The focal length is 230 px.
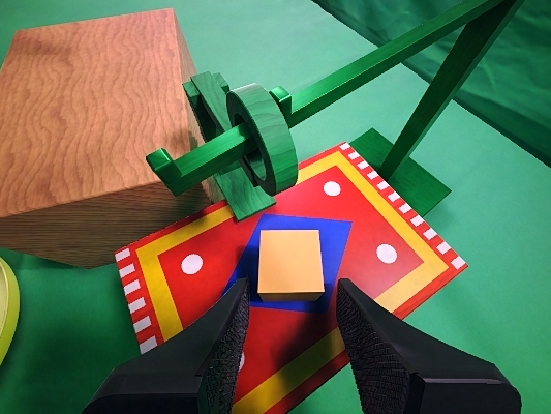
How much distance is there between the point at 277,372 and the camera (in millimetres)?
113

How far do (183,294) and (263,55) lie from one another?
0.381m

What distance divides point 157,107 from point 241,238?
11.3cm

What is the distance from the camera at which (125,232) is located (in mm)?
188

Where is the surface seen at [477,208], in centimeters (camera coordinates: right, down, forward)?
(21.9, 0.2, 24.0)

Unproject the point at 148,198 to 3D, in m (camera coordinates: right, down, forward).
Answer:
(-0.082, -0.006, 0.156)

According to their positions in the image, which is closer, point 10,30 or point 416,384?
point 416,384

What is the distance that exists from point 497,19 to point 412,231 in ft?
0.374

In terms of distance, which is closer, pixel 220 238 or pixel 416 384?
pixel 416 384

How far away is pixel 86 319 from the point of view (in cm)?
21.3

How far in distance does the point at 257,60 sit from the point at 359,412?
0.444 m

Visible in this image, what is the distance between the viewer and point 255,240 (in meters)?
0.147

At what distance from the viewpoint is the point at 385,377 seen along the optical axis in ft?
0.211

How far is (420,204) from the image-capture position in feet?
0.729

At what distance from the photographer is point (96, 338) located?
0.205m

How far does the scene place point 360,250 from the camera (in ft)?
0.462

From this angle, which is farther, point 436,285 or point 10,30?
point 10,30
